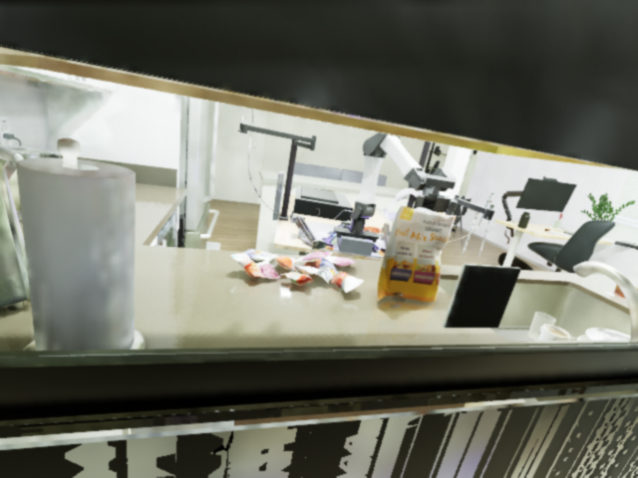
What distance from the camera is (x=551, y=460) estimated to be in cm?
72.9

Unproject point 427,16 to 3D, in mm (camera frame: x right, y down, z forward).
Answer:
(117, -241, 342)

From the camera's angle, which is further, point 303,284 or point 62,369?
point 303,284

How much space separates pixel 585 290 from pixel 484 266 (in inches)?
45.59

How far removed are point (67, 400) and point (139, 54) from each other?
0.420 m

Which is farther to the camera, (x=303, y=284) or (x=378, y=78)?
(x=303, y=284)

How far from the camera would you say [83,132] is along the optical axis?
5.294 ft

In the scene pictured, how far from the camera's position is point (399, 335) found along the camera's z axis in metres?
0.730

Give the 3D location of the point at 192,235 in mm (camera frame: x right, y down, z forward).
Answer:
(-775, -21, 1946)

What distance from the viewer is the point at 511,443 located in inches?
26.25

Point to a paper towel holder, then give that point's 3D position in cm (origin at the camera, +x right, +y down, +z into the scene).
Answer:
[67,144], at (-32.7, -12.3, 41.2)

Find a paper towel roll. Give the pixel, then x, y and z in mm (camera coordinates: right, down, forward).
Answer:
(85, 281), at (-316, 57, 428)

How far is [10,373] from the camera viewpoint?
36.1cm

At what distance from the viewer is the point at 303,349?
0.465m

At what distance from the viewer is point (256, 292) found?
0.810 m

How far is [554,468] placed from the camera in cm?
74.4

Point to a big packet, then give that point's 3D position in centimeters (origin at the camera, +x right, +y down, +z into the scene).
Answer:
(423, 243), at (28.5, 1.2, 86.7)

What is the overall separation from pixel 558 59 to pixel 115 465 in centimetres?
80.5

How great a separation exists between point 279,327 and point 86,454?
0.358 m

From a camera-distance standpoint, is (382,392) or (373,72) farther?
(382,392)
